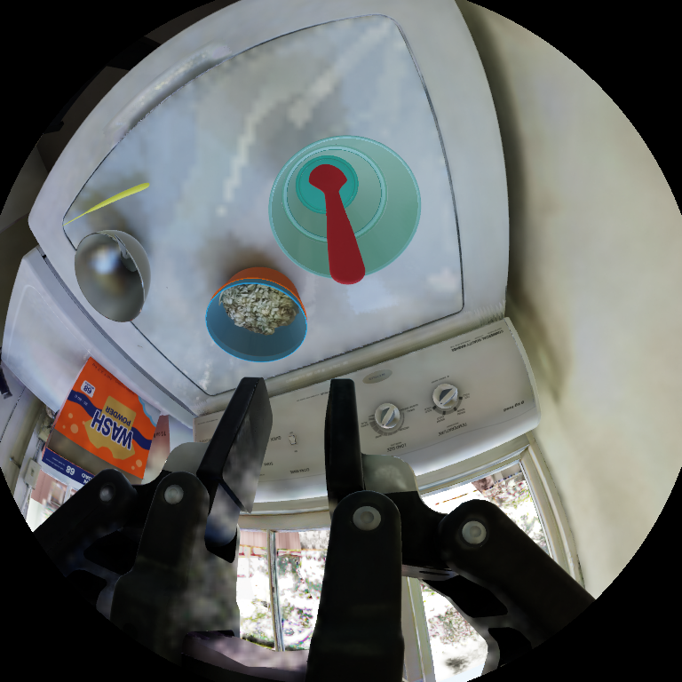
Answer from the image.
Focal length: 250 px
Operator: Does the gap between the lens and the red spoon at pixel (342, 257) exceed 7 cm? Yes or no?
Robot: yes
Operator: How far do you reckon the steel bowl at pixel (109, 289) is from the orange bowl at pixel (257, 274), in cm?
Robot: Just about 23.0 cm.
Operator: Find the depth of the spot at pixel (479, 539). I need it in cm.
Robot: Its depth is about 2.8 cm.
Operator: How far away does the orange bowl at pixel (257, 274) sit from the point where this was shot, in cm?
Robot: The camera is 24.6 cm from the orange bowl at pixel (257, 274).
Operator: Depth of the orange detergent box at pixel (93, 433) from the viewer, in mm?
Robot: That's 294 mm.
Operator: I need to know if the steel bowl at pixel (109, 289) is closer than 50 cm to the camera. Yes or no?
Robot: yes
